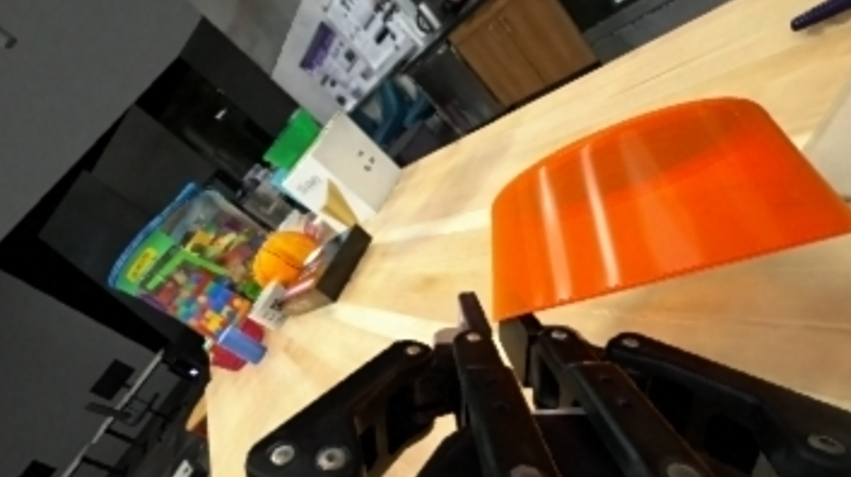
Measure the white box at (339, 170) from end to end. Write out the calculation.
Real size ≈ 15.7 cm
Endpoints: (311, 147), (383, 207)
Apparent size = √((383 - 311)² + (207 - 147)²) = 94 px
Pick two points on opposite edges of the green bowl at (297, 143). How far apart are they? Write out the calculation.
Real size ≈ 10.9 cm
Endpoints: (274, 166), (313, 118)
Apparent size = √((313 - 274)² + (166 - 118)²) = 62 px
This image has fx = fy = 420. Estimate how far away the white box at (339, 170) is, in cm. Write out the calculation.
Distance = focal length · real size / apparent size = 420 · 15.7 / 94 = 70.1 cm
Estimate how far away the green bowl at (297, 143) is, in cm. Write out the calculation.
Distance = focal length · real size / apparent size = 420 · 10.9 / 62 = 73.8 cm
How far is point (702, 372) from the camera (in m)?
0.103
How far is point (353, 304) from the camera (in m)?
0.545
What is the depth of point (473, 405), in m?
0.088
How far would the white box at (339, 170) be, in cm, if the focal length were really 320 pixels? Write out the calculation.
Distance = focal length · real size / apparent size = 320 · 15.7 / 94 = 53.4 cm
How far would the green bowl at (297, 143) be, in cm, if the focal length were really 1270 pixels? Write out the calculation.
Distance = focal length · real size / apparent size = 1270 · 10.9 / 62 = 223.3 cm
